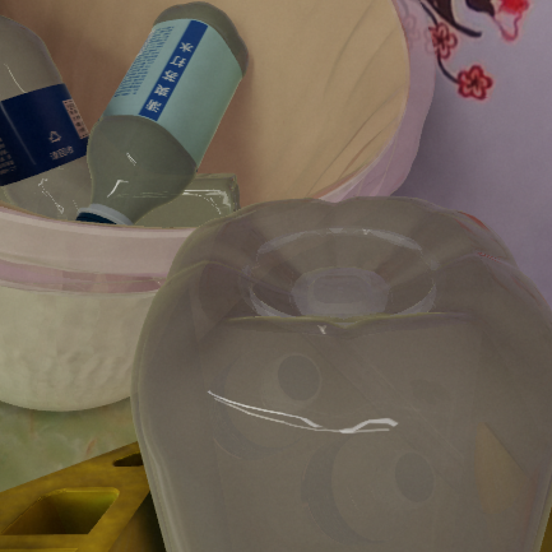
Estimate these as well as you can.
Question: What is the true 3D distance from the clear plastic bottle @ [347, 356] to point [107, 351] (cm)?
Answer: Roughly 21.5 centimetres in a straight line.

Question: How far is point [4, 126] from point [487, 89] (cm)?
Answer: Estimated: 27.4 centimetres.

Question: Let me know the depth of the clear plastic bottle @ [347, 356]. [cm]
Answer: Around 4.8 centimetres.

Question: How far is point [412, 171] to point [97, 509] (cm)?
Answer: 33.2 centimetres

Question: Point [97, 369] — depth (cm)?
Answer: Roughly 27.5 centimetres from the viewpoint.

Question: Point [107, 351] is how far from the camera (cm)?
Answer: Point [107, 351] sits about 24.4 centimetres away.

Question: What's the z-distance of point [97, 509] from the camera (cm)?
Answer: Around 7.7 centimetres.

